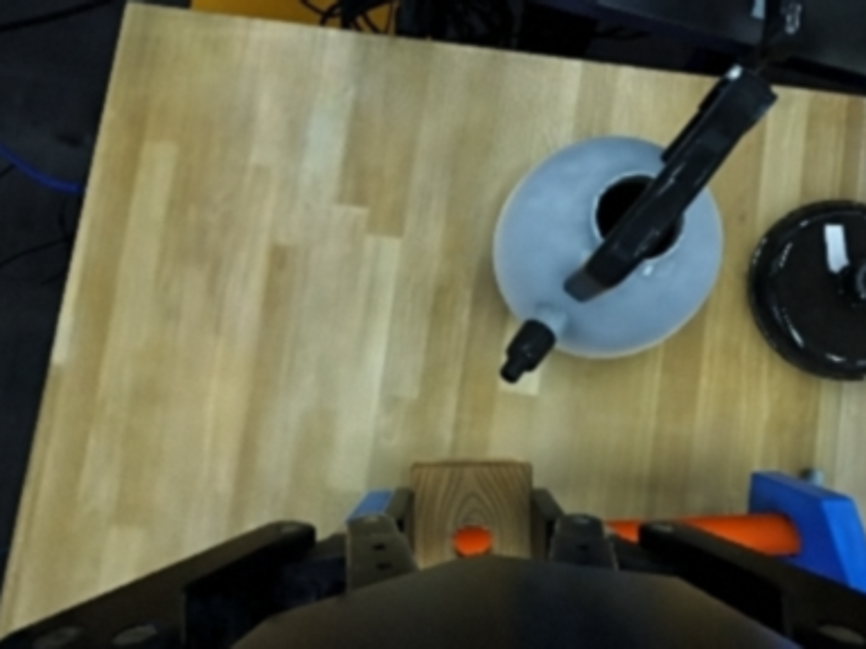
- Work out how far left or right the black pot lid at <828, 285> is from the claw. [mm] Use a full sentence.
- Compared with the fingertips, the black pot lid at <828, 285> sits off to the side by 235 millimetres to the right.
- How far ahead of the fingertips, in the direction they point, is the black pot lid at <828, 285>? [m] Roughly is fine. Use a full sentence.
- In the pointing direction, the distance still to close between the jaws and the black pot lid at <828, 285> is 0.13 metres.
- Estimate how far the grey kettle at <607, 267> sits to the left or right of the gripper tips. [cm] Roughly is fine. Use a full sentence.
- To line the gripper up with the grey kettle at <607, 267>, it needs to move 6 centimetres to the right.
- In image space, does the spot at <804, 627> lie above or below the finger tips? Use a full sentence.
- The spot at <804, 627> appears below the finger tips in the photo.
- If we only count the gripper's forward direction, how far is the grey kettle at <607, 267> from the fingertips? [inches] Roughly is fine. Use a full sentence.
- The grey kettle at <607, 267> lies ahead of the gripper tips, along the gripper axis, by 1 inch.
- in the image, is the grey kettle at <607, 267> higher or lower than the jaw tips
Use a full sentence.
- The grey kettle at <607, 267> is higher in the image.
